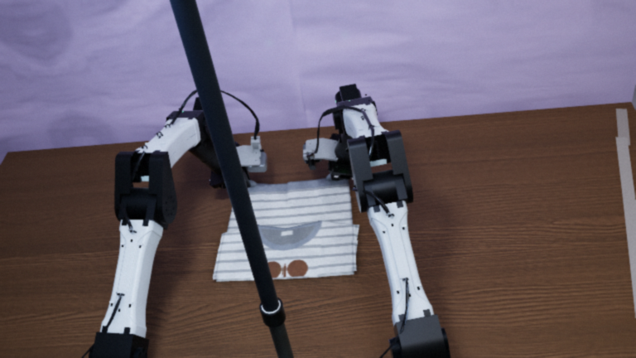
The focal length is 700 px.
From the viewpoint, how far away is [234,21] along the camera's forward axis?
5.157 feet

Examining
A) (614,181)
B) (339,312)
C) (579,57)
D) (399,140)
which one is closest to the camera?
(399,140)

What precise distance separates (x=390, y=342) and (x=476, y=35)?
801mm

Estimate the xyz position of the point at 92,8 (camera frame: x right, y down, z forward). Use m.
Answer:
(-0.508, -0.383, 1.563)

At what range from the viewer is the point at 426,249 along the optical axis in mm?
1421

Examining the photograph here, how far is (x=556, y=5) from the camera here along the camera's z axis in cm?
151.8

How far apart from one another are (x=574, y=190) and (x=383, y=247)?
1.891 ft

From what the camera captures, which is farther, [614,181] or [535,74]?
[535,74]

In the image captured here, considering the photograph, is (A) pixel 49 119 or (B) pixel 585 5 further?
(A) pixel 49 119

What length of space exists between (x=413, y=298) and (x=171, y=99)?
905 mm

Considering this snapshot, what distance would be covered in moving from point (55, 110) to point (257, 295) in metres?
0.77

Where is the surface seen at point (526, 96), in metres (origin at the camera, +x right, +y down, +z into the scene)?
(0.504, -0.200, 1.683)

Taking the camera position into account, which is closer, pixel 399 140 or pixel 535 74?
pixel 399 140

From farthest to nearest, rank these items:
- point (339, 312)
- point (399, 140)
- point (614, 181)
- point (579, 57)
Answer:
point (579, 57) > point (614, 181) > point (339, 312) > point (399, 140)

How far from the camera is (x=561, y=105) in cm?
169.8

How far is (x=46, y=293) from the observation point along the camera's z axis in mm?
1467

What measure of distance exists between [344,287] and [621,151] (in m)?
0.71

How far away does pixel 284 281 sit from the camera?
140.8 cm

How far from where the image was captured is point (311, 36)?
159.1 centimetres

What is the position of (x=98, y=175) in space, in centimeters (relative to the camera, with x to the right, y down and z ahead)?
(-54.8, -0.9, 173.8)

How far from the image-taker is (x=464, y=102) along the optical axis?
5.582 ft

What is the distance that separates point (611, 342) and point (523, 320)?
150mm

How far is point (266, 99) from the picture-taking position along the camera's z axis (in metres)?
1.72
